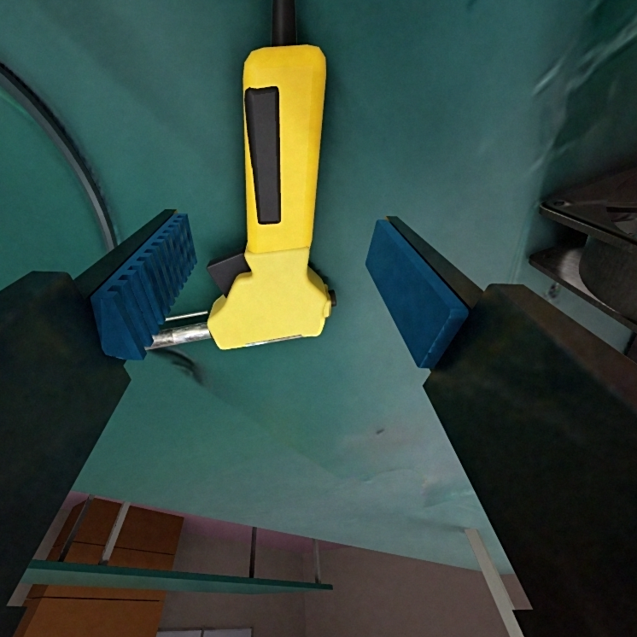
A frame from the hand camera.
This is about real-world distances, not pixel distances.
Euclidean distance pixel (103, 37) to pixel (511, 158) ... 20.2 cm
camera-to-pixel (103, 37) distance ... 10.2 cm
pixel (86, 50) distance from viewpoint ... 10.2 cm
